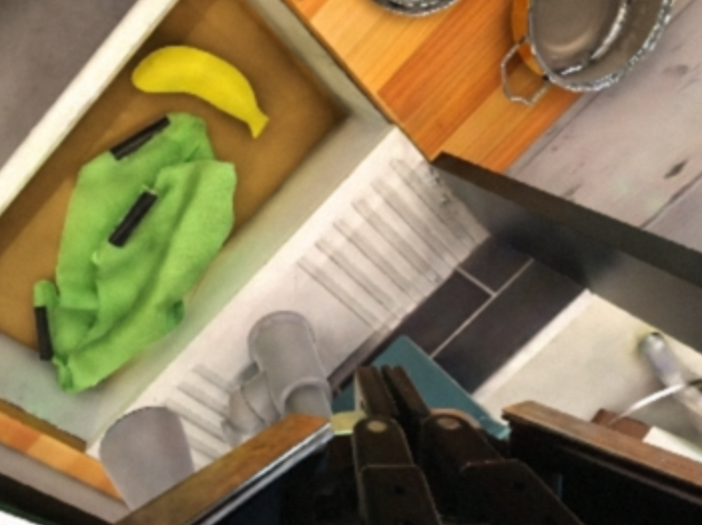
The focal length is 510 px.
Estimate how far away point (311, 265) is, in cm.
35.8
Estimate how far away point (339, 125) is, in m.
0.41
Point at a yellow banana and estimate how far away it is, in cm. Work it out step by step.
Position in the image: (195, 75)
Edge pixels: (144, 58), (256, 106)
Span in pixels = sqrt((256 - 144)^2 + (106 - 58)^2) = 122 px
Actual span: about 8.3 cm
Depth = focal length * actual span / span in pixels = 510 * 8.3 / 122 = 34.7 cm
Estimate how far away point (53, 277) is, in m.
0.41
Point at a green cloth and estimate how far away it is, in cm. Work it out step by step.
Position in the image: (171, 227)
Edge pixels: (56, 382), (200, 117)
Span in pixels = sqrt((200 - 56)^2 + (382 - 117)^2) = 302 px
Actual span: about 24.4 cm
Depth = focal length * actual span / span in pixels = 510 * 24.4 / 302 = 41.2 cm
